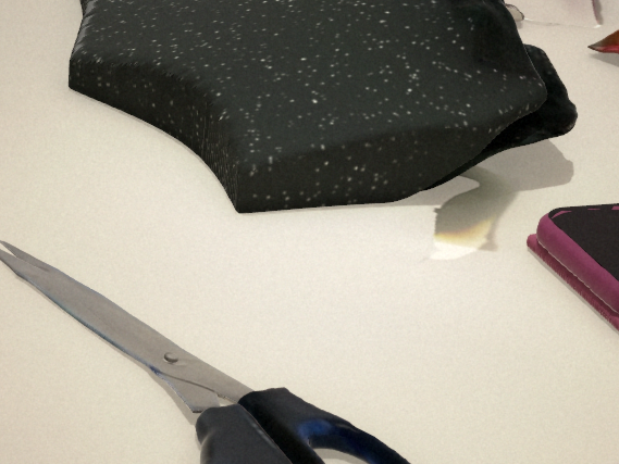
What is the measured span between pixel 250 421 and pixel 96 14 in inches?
12.55

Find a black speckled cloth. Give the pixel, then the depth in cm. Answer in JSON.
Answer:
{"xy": [348, 70], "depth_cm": 82.1}

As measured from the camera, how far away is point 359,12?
0.849 m

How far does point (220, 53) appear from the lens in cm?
84.2

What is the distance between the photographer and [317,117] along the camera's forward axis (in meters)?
0.800

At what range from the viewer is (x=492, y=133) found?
0.808m

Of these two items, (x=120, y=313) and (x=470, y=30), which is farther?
(x=470, y=30)

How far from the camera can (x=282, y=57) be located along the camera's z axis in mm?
832

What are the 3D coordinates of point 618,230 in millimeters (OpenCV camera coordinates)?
(107, 0, 765)

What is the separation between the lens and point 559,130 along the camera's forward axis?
32.62 inches

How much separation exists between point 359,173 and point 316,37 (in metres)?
0.070

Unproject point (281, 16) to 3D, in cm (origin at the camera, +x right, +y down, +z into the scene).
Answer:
(-1.1, -8.4, 85.8)

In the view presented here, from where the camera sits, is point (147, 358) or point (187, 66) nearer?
point (147, 358)

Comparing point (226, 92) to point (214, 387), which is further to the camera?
point (226, 92)

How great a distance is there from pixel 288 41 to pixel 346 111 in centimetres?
5.2

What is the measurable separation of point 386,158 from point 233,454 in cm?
20.8

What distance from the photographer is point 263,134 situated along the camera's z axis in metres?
0.795

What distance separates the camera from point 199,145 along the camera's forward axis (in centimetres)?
82.9
